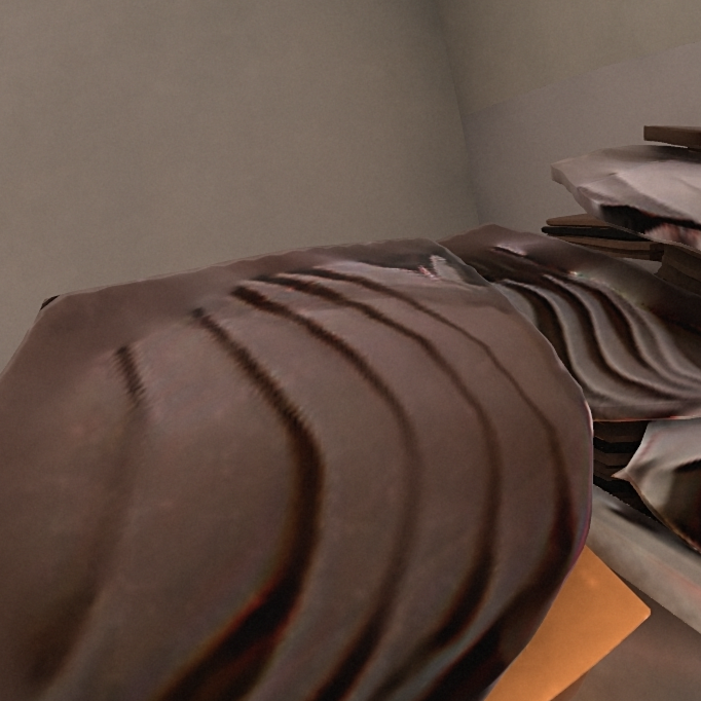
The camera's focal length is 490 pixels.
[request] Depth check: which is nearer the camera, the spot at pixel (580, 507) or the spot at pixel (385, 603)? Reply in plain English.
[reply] Between the spot at pixel (385, 603) and the spot at pixel (580, 507), the nearer to the camera turns out to be the spot at pixel (385, 603).
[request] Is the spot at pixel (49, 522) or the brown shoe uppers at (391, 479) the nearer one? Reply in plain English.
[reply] Looking at the spot at pixel (49, 522) and the brown shoe uppers at (391, 479), the camera sits closer to the spot at pixel (49, 522).
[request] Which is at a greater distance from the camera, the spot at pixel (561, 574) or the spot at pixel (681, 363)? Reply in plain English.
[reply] When the spot at pixel (561, 574) and the spot at pixel (681, 363) are compared by camera distance, the farther is the spot at pixel (681, 363).
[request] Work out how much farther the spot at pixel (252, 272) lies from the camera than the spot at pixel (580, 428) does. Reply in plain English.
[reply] The camera's distance to the spot at pixel (252, 272) is greater than its distance to the spot at pixel (580, 428) by 1.1 inches.
